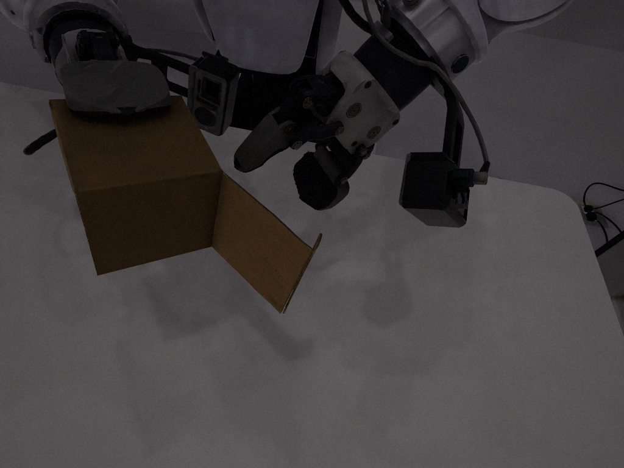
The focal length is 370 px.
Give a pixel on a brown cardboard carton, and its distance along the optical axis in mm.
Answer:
(162, 180), 213 mm

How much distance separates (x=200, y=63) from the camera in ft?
1.09

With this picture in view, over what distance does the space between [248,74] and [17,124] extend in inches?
32.52

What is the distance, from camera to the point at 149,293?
404 mm

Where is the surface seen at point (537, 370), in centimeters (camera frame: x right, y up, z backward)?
(25.0, -15.1, -40.9)

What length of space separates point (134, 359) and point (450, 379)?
32.4 centimetres

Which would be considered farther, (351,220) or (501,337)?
(351,220)

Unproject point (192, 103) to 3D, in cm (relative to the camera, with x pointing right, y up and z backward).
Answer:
(-11.5, 12.6, -35.4)

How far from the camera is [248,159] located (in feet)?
0.91

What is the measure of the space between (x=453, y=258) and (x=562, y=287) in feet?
0.47

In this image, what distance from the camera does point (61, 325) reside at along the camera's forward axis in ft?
1.23

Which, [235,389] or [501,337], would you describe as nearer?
[235,389]

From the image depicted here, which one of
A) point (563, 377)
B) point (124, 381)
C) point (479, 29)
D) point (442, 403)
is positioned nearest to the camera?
point (479, 29)

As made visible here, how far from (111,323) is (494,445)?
0.40 m

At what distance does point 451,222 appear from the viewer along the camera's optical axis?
0.867 feet

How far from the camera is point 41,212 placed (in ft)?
1.46

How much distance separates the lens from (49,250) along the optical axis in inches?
16.47

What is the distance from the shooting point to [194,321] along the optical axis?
39.3cm
